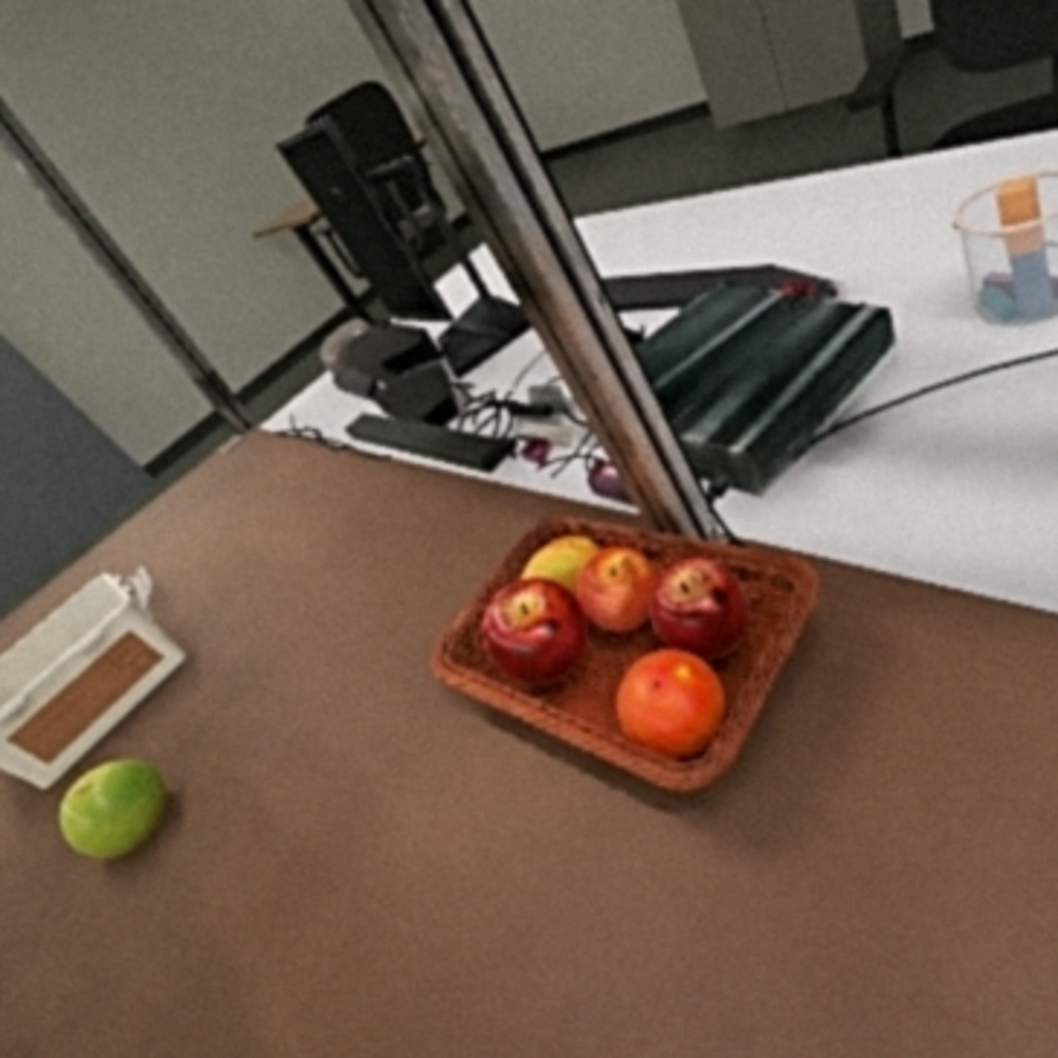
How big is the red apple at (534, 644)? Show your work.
True span ≈ 8.2 cm
Edge pixels: (534, 577), (534, 683)
Span in the image = 683 − 577 = 106 px
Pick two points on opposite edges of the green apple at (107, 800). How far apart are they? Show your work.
True span ≈ 8.2 cm
Edge pixels: (84, 776), (144, 837)
Span in the image = √((144 − 84)² + (837 − 776)²) = 86 px
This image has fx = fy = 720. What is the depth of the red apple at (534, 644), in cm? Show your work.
Depth = focal length × true span ÷ span in the image = 720 × 8.2 ÷ 106 = 55.7 cm
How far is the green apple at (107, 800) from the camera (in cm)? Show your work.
Depth = focal length × true span ÷ span in the image = 720 × 8.2 ÷ 86 = 68.7 cm
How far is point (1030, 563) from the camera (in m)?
0.502
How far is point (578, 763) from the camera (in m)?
0.540
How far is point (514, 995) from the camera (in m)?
0.437
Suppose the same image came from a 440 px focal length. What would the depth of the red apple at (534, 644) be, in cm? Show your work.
Depth = focal length × true span ÷ span in the image = 440 × 8.2 ÷ 106 = 34.0 cm
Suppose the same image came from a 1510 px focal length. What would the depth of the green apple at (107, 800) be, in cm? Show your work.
Depth = focal length × true span ÷ span in the image = 1510 × 8.2 ÷ 86 = 144.0 cm
